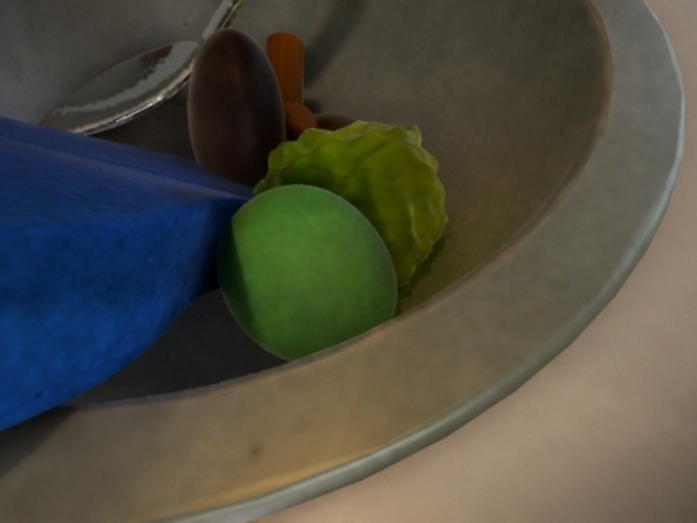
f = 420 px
The estimated distance from the spot at pixel (339, 16) to the toy lime at (293, 259) is 4.2 in.
The camera sees the spot at pixel (339, 16) at a depth of 5.4 in.
The camera sees the spot at pixel (162, 361) at a depth of 3.6 in.
